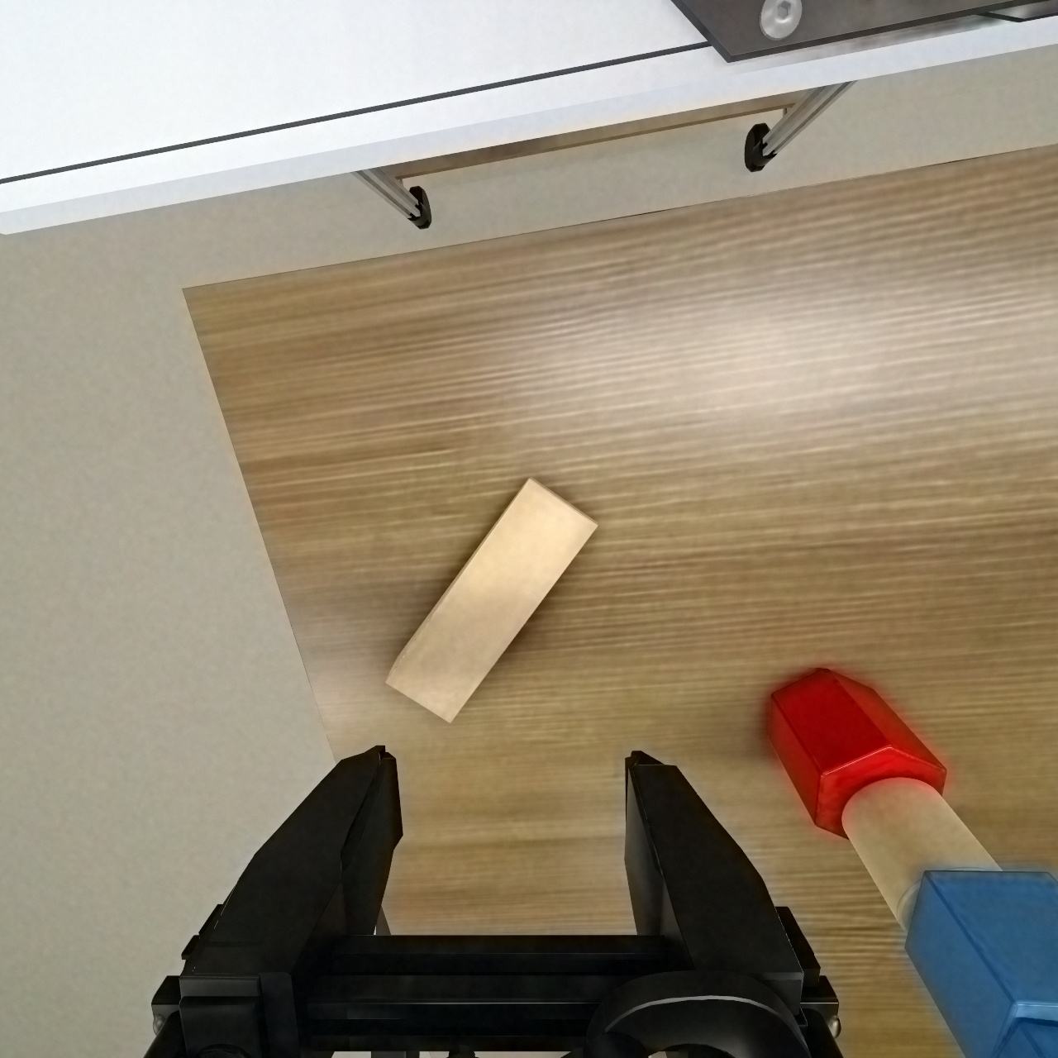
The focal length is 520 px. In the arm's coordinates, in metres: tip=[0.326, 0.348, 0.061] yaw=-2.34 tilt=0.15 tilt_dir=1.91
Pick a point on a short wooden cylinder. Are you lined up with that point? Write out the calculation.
Short wooden cylinder: at (893, 850)
Spot straight below the gripper: (529, 627)
Offset right in the picture ≈ 0.104 m
Offset up in the picture ≈ -0.030 m
Picture right, in the arm's axes = (cos(yaw), sin(yaw)) = (cos(-2.34), sin(-2.34)) = (-0.696, -0.718)
Picture up, in the arm's axes = (-sin(yaw), cos(yaw)) = (0.718, -0.696)
Move = offset right · picture right + offset up · picture up = 0.104 · (-0.696, -0.718) + (-0.030) · (0.718, -0.696) = (-0.094, -0.054) m
Target = tip + move = (0.326, 0.348) + (-0.094, -0.054) = (0.232, 0.294) m
Distance to move = √((-0.094)² + (-0.054)²) = 0.108 m
Lined up (within 0.02 m)? 0.108 ≥ 0.02, so no
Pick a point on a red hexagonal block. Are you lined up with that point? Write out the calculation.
Red hexagonal block: at (831, 719)
Spot straight below the gripper: (529, 627)
Offset right in the picture ≈ 0.103 m
Offset up in the picture ≈ -0.017 m
Picture right, in the arm's axes = (cos(yaw), sin(yaw)) = (cos(-2.34), sin(-2.34)) = (-0.696, -0.718)
Picture up, in the arm's axes = (-sin(yaw), cos(yaw)) = (0.718, -0.696)
Move = offset right · picture right + offset up · picture up = 0.103 · (-0.696, -0.718) + (-0.017) · (0.718, -0.696) = (-0.084, -0.062) m
Target = tip + move = (0.326, 0.348) + (-0.084, -0.062) = (0.242, 0.286) m
Distance to move = √((-0.084)² + (-0.062)²) = 0.104 m
Lined up (within 0.02 m)? 0.104 ≥ 0.02, so no
